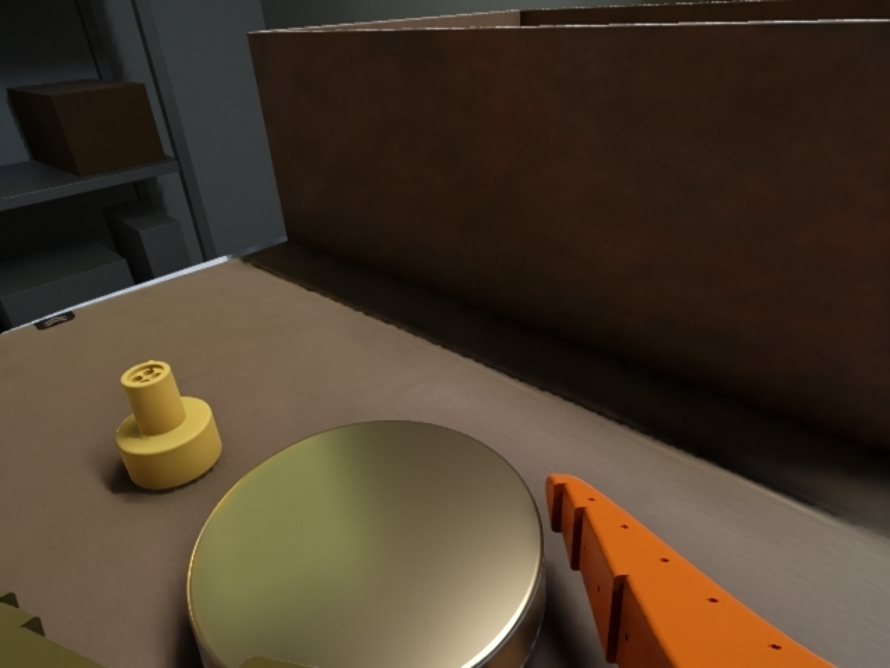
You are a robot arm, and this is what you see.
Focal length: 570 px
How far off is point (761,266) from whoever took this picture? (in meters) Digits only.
0.157
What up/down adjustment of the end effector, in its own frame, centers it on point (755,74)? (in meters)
0.088 up
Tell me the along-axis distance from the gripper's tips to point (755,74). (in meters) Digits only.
0.040
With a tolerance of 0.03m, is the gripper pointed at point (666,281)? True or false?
False.
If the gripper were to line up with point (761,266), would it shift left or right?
right
